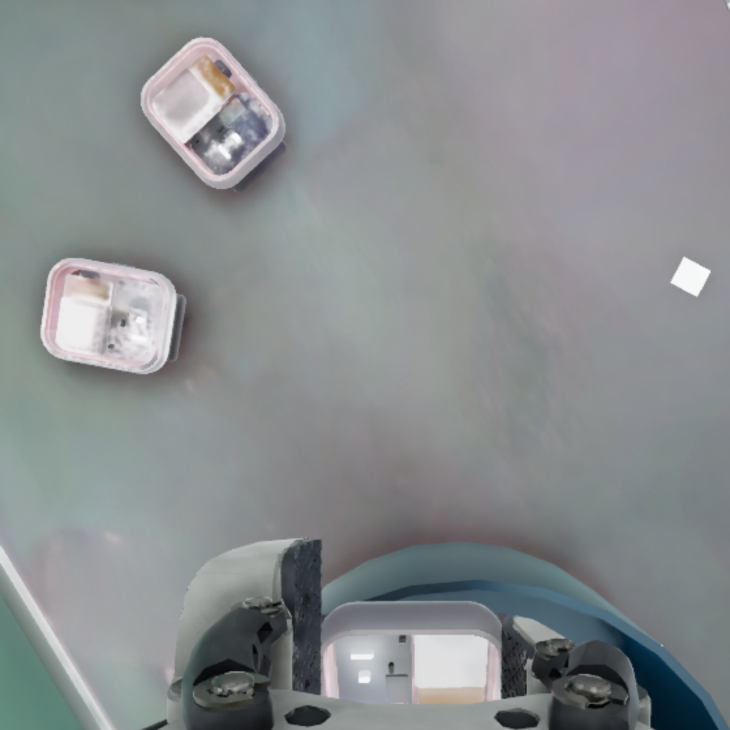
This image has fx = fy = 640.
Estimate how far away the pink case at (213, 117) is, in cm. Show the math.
Real size ≈ 3.8 cm
Edge pixels: (177, 151), (255, 80)
Size in pixels = √((255 - 177)² + (151 - 80)²) = 105 px
Depth = focal length × real size / size in pixels = 640 × 3.8 / 105 = 23.2 cm
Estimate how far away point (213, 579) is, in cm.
11.8
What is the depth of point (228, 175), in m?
0.232
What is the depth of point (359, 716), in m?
0.079
